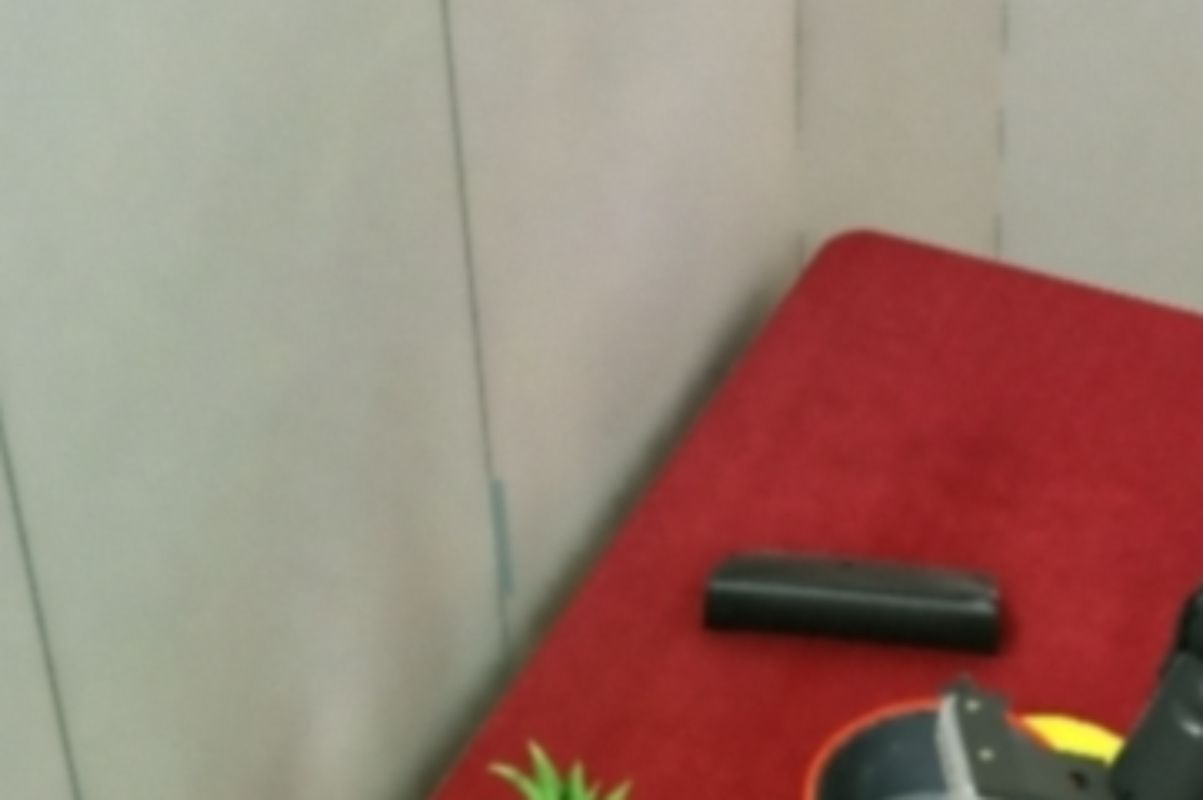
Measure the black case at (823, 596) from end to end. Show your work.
Actual size ~ 17.1 cm
Edge pixels: (706, 586), (998, 613)
Apparent size = sqrt((998 - 706)**2 + (613 - 586)**2) = 293 px
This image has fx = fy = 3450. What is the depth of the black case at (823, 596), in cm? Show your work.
Distance = focal length * actual size / apparent size = 3450 * 17.1 / 293 = 201.3 cm
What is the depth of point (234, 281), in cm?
162.9
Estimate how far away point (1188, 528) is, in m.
2.098
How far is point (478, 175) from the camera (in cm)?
185.6
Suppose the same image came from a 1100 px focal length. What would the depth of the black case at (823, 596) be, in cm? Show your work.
Distance = focal length * actual size / apparent size = 1100 * 17.1 / 293 = 64.2 cm
